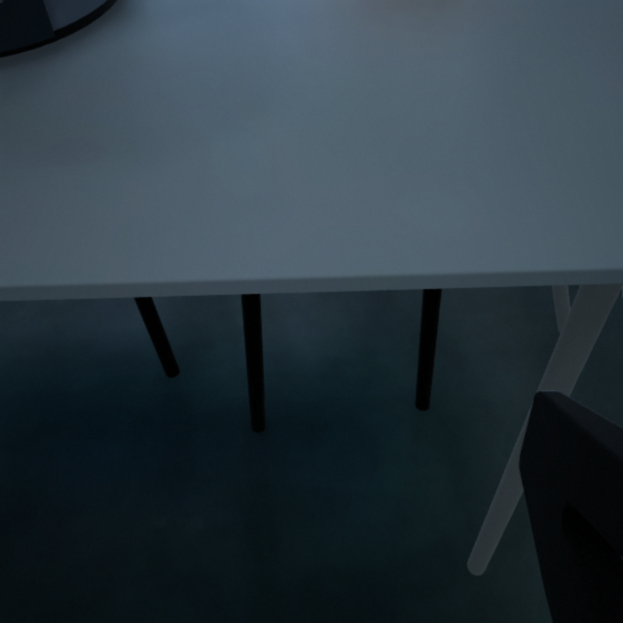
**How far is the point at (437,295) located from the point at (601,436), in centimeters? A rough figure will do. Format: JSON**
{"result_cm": 85}

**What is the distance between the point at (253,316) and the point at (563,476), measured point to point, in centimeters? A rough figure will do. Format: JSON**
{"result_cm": 82}

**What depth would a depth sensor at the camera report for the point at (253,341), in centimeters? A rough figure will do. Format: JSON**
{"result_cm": 92}

